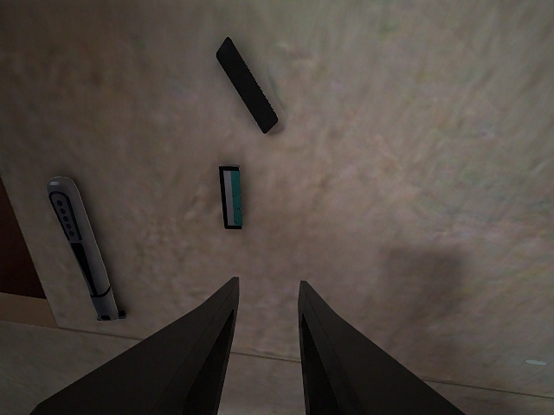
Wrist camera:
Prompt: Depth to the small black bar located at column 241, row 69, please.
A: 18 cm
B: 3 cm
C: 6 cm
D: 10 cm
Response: D

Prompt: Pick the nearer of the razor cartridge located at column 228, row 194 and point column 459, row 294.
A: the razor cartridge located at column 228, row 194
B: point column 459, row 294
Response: A

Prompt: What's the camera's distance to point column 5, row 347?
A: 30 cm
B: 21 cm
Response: B

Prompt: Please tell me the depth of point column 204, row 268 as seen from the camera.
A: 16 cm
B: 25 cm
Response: A

